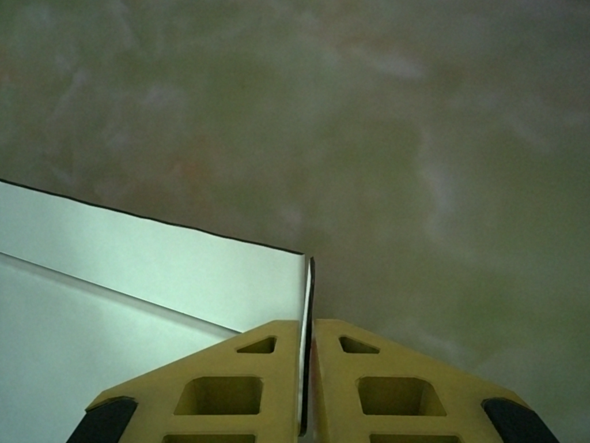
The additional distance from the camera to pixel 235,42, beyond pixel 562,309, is 4cm.
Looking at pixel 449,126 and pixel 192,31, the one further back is pixel 192,31.
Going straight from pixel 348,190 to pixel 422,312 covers 5cm.
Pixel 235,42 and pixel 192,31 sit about 2cm from each other.
